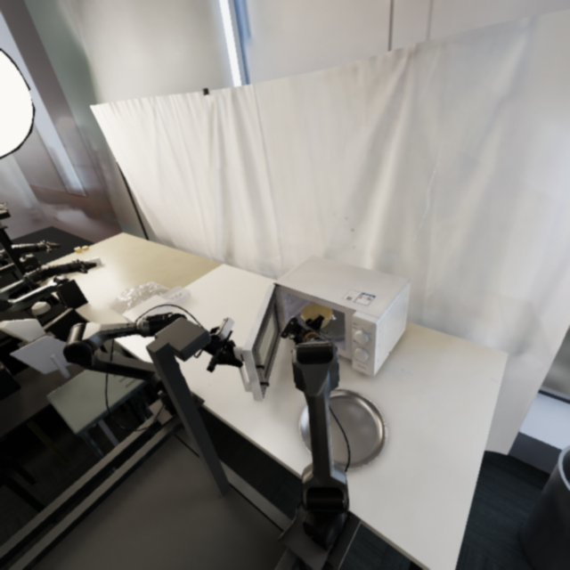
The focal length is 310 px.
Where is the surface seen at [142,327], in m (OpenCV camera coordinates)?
(-0.396, 0.118, 0.868)

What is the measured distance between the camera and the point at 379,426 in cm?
91.8

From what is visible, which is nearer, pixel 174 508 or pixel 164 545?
pixel 164 545

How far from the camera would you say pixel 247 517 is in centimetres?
78.9

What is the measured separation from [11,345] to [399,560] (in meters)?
1.973

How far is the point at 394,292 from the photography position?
104.7 centimetres

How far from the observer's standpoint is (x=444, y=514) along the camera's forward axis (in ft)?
2.378

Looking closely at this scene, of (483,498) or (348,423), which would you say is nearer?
(348,423)

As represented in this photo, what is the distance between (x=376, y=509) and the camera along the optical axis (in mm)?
748

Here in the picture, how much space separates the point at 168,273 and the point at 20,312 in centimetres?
83.4

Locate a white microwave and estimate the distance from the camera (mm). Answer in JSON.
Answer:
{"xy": [324, 285], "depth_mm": 1134}

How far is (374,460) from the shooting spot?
0.843 metres

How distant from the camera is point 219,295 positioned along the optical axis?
5.351 feet

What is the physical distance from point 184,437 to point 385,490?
2.017 ft

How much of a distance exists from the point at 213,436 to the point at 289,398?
0.976 m

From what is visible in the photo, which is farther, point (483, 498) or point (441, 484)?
point (483, 498)

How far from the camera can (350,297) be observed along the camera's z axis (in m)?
1.050

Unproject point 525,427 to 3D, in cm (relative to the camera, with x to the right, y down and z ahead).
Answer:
(109.9, 65.4, 142.4)
